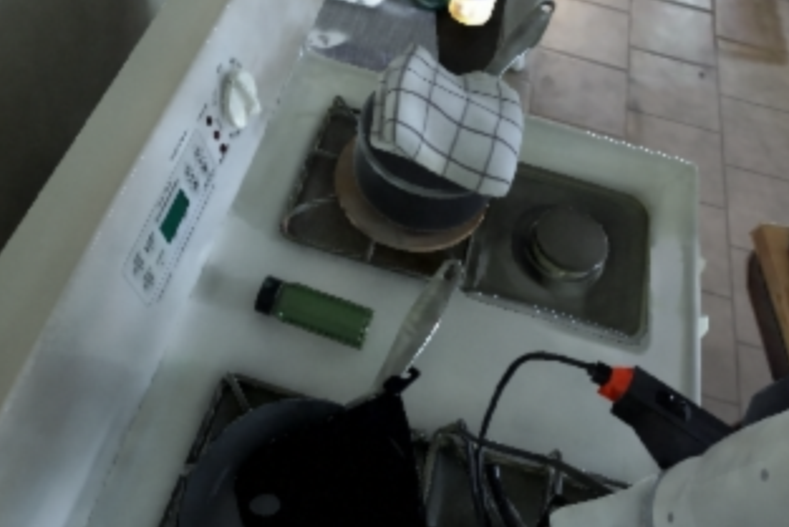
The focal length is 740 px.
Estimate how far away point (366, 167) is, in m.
0.78
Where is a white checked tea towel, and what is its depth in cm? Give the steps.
Pixel: (475, 132)
Endpoints: (376, 88), (519, 148)
Size in pixels = √((519 - 376)² + (148 - 88)²) = 155 px
Physical size ≈ 15.7 cm
Distance = focal length · physical size / size in pixels = 740 · 15.7 / 155 = 75.0 cm
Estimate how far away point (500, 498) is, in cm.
60.2
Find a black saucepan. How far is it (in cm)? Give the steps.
Pixel: (457, 213)
Endpoints: (353, 172), (468, 221)
Size in pixels = √((468 - 353)² + (221 - 172)²) = 125 px
Physical size ≈ 13.7 cm
Distance = focal length · physical size / size in pixels = 740 · 13.7 / 125 = 81.1 cm
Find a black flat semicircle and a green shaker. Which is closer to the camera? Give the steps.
Black flat semicircle: pixel (326, 505), depth ≈ 64.3 cm
Green shaker: pixel (341, 318), depth ≈ 75.3 cm
Depths: 64.3 < 75.3
Closer: black flat semicircle
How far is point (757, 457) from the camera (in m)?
0.34
